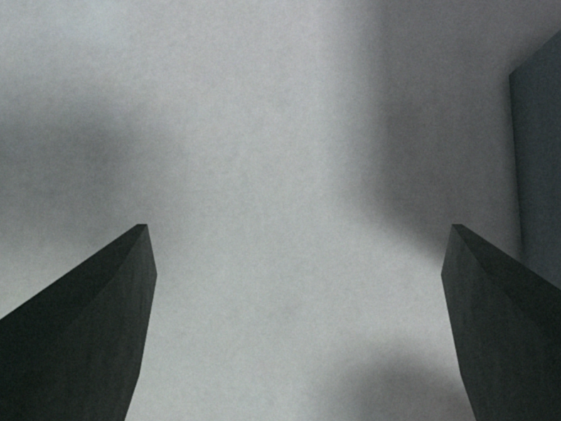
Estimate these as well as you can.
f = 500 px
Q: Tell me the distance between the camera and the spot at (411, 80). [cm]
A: about 18.3 centimeters
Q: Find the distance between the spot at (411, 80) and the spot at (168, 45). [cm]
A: about 9.2 centimeters
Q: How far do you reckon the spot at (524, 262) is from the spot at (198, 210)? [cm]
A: about 11.7 centimeters
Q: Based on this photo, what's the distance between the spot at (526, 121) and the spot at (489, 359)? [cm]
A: about 13.2 centimeters
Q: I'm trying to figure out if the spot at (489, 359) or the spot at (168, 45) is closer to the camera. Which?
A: the spot at (489, 359)
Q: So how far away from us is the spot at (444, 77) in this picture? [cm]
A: about 18.3 centimeters
